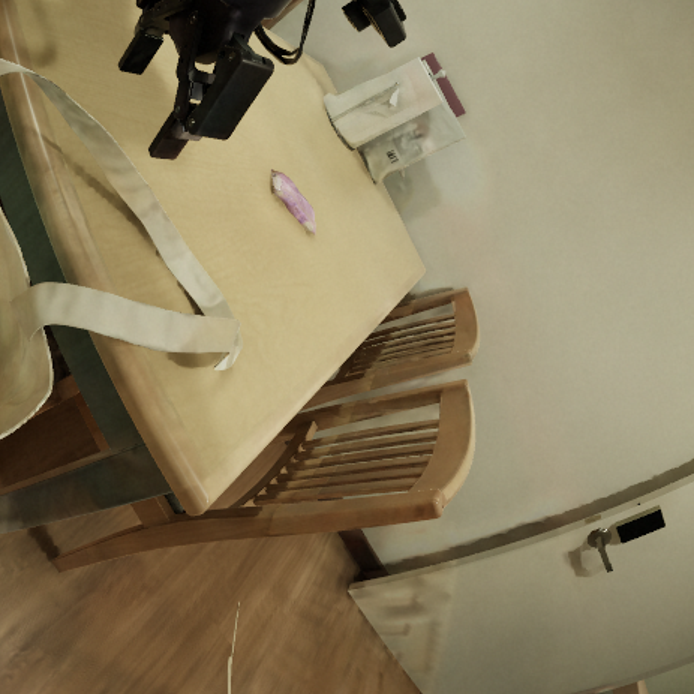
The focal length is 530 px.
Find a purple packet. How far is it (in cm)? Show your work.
Location: (300, 204)
Edges: (271, 172), (316, 227)
Span in the image = √((316 - 271)² + (227 - 172)²) = 71 px
Actual span ≈ 11.8 cm
Distance = focal length × actual span / span in the image = 530 × 11.8 / 71 = 88.1 cm
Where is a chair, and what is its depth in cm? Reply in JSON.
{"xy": [388, 361], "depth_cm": 135.3}
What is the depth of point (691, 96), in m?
1.36
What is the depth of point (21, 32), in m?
0.40
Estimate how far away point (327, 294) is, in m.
0.84
